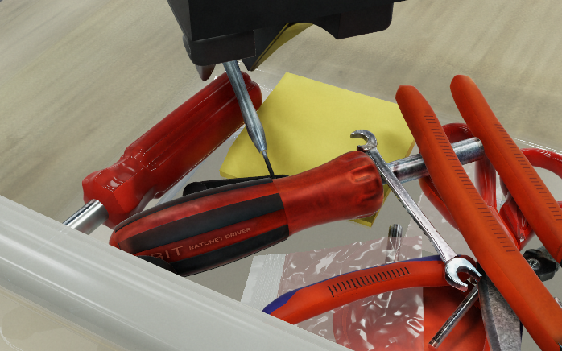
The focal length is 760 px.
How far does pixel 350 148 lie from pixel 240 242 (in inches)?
3.36

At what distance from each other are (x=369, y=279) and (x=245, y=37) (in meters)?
0.099

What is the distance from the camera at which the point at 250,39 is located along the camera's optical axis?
0.240 metres

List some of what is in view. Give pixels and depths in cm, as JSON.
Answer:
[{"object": "side cutter", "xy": [353, 286], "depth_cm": 27.2}, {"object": "small wrench", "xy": [428, 229], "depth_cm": 29.3}, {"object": "silver metal rod", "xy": [466, 305], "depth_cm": 28.6}]

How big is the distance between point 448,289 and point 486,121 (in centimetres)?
7.7

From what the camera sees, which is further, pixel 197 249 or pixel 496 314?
pixel 197 249

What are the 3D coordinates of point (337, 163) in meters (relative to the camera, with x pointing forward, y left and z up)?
(0.311, -0.023, 0.005)

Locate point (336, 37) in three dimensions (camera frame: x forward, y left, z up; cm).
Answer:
(25.2, -1.8, 4.6)

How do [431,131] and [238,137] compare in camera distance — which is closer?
[431,131]

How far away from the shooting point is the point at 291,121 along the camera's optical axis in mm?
367

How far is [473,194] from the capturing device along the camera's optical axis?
0.291 metres

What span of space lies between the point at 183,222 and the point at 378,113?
126mm

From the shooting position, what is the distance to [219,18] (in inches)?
6.90

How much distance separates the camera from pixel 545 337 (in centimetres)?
25.5

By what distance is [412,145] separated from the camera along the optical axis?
36.1 cm

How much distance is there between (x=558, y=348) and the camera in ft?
0.828

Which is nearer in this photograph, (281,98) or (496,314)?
(496,314)

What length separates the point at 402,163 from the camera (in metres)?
0.320
